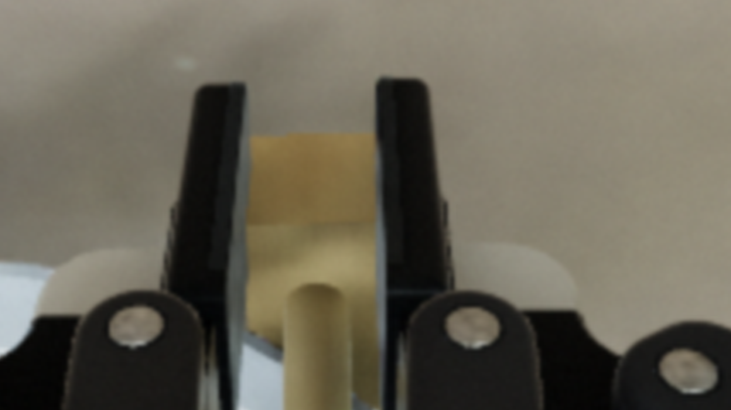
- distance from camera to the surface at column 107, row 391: 0.11 meters
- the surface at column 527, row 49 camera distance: 0.21 meters
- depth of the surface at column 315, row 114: 0.22 meters
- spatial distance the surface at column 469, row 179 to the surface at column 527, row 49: 0.04 meters
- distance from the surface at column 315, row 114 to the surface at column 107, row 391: 0.12 meters
